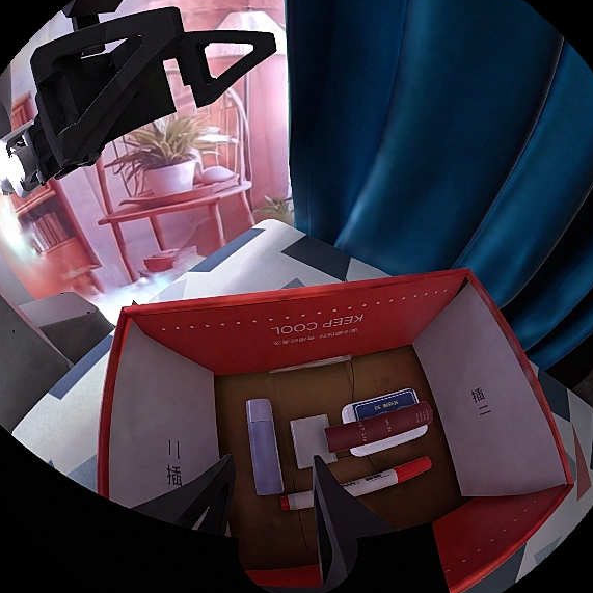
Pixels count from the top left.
Question: Pixel (111, 465) and the dark red cylinder tube at (365, 428): which of them is farther from the lens?
A. the dark red cylinder tube at (365, 428)
B. pixel (111, 465)
Answer: A.

Question: Guess how far the lavender tube at (260, 435) is from the lens.
A. 7.1 inches
B. 12.8 inches
Answer: A.

Question: Depth ordering question: pixel (407, 456) in front of pixel (534, 442) relative to the camera?
A. Yes
B. No
Answer: B.

Question: From this vantage point, how far off is the red white marker at (377, 480)?
A. 9.7 inches
B. 6.7 inches
Answer: B.

